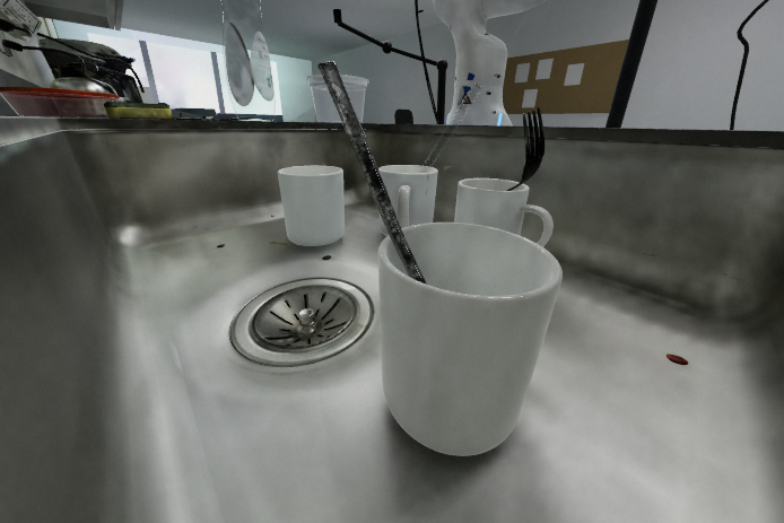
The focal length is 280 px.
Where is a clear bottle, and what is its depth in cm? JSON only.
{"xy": [244, 98], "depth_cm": 49.9}
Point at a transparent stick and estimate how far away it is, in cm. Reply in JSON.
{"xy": [451, 130], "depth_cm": 29.9}
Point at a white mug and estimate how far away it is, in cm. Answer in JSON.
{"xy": [480, 327], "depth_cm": 9.5}
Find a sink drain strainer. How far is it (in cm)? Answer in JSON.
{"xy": [272, 322], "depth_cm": 24.2}
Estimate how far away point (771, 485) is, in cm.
11.3
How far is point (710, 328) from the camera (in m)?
0.215
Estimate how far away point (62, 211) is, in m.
0.171
